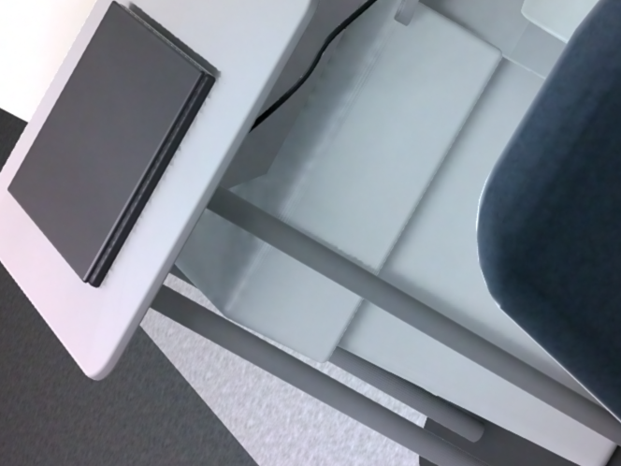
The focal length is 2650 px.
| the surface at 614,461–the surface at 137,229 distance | 2 feet |
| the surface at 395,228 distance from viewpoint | 9 feet |
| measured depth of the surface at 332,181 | 8 feet |
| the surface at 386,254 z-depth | 9 feet |
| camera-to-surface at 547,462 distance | 10 feet |
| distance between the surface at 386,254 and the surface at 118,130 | 1 foot |
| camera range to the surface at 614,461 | 9 feet |
